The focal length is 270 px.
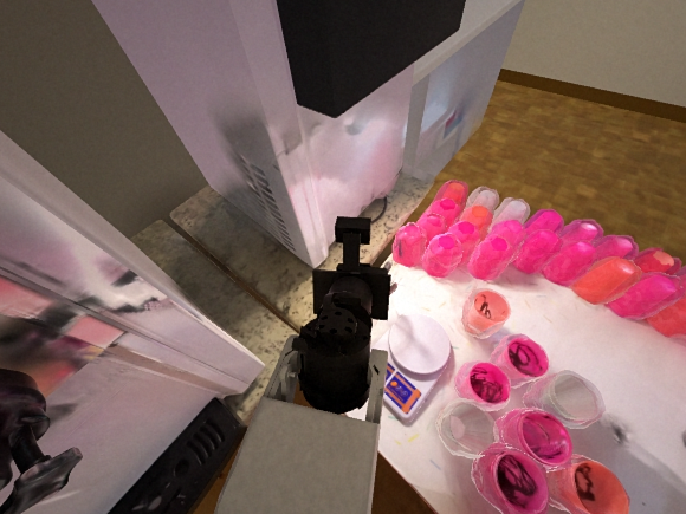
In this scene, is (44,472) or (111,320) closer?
(44,472)

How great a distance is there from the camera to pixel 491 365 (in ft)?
1.720

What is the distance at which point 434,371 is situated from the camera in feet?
1.960

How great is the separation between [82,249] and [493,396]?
2.192ft

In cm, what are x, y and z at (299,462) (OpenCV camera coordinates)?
(-2.7, 13.1, 17.4)

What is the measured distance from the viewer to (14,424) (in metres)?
0.228

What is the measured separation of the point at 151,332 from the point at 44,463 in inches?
5.13

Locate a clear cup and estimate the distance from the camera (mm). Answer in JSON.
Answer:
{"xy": [575, 401], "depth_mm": 510}

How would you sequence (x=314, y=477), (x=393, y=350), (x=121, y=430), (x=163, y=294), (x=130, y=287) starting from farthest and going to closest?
(x=393, y=350), (x=121, y=430), (x=163, y=294), (x=130, y=287), (x=314, y=477)

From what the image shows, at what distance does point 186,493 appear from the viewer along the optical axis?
0.472 meters

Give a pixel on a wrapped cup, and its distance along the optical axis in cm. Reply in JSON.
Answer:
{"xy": [437, 226], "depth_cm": 72.1}

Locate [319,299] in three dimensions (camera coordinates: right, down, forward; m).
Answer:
(-0.029, 0.057, 0.365)

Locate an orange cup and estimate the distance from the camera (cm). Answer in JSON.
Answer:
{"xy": [597, 508], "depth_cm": 43.3}

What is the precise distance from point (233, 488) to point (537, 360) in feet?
1.973

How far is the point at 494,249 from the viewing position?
0.669m

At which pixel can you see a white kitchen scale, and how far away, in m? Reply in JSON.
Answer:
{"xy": [421, 334], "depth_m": 0.643}

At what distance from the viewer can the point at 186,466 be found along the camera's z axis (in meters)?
0.492

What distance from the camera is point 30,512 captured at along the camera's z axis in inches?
13.59

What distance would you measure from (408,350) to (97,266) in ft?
1.876

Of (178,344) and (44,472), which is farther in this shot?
(178,344)

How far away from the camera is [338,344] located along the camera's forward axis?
221 mm

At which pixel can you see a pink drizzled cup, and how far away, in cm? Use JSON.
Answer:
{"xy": [541, 437], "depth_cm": 49.3}
